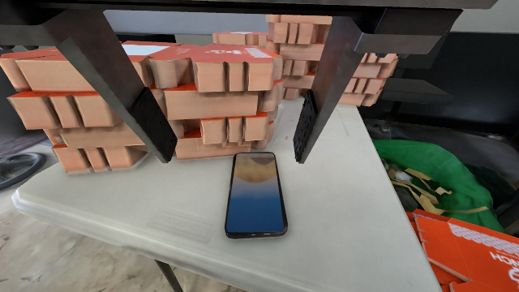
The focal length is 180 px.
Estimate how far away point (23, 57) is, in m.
0.239
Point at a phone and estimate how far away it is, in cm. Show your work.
Pixel: (266, 201)
Edges: (227, 196), (282, 193)
Apparent size = sqrt((282 - 227)^2 + (196 - 193)^2) = 55 px
True size ≈ 8.3 cm
Depth = focal length * true size / apparent size = 180 * 8.3 / 55 = 27.2 cm
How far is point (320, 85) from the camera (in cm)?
9.3
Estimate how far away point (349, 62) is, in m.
0.072
